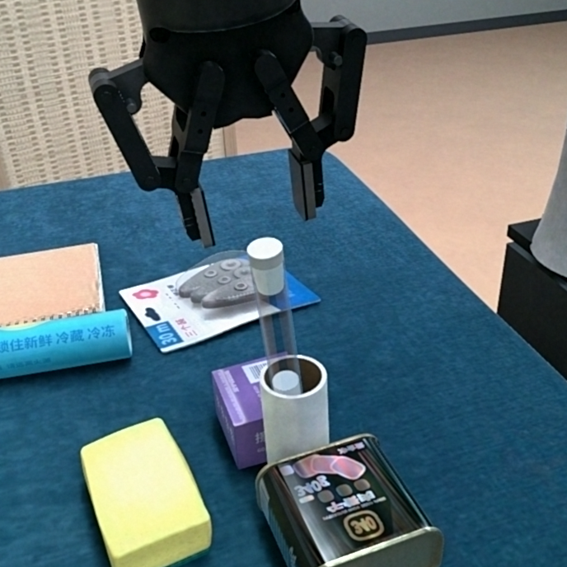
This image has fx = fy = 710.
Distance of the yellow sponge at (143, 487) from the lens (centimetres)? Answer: It's roughly 48.7 cm from the lens.
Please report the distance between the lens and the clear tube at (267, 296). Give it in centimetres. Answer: Somewhere near 42.0 cm.
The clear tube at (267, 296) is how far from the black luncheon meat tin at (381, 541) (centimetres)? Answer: My estimate is 16.3 cm.
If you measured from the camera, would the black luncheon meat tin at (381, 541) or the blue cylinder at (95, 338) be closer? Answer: The black luncheon meat tin is in front.
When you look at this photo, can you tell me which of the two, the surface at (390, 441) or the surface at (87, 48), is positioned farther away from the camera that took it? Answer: The surface at (87, 48) is the more distant one.
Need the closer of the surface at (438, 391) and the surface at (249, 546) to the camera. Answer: It's the surface at (249, 546).
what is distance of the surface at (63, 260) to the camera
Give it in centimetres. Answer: That's 81.1 cm.
